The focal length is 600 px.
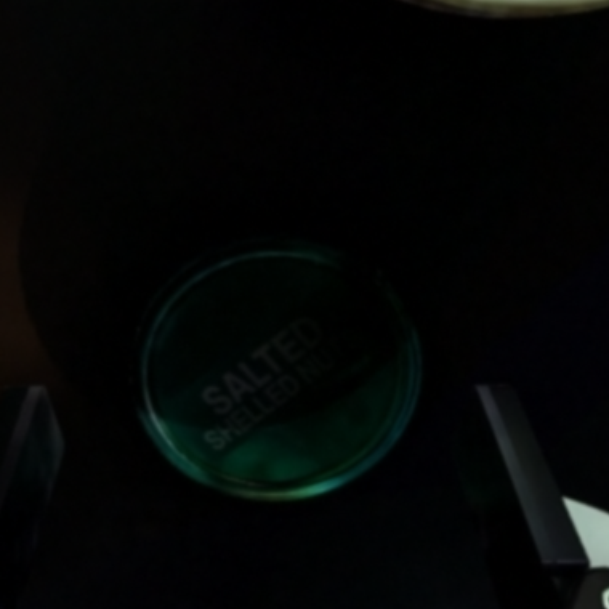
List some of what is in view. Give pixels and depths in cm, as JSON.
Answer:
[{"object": "green round lid", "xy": [266, 372], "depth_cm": 17.9}]

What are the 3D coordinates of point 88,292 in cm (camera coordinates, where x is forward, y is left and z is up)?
(17.0, 6.3, 0.4)

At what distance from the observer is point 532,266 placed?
18.0 centimetres

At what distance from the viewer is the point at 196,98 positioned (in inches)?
6.08

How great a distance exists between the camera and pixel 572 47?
15.9cm

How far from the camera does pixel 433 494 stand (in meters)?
0.207

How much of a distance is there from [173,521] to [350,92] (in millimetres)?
147

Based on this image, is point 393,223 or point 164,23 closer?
point 164,23

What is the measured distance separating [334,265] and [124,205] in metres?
0.060

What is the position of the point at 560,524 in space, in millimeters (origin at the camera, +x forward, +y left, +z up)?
(101, -40, -35)

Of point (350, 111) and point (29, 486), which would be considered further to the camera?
point (350, 111)

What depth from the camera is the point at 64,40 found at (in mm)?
146

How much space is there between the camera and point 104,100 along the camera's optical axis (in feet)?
0.499

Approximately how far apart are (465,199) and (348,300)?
0.042m

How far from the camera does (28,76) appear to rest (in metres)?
0.148

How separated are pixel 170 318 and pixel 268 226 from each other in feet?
0.125

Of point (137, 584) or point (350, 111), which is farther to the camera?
point (137, 584)

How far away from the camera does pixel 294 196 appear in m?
0.166
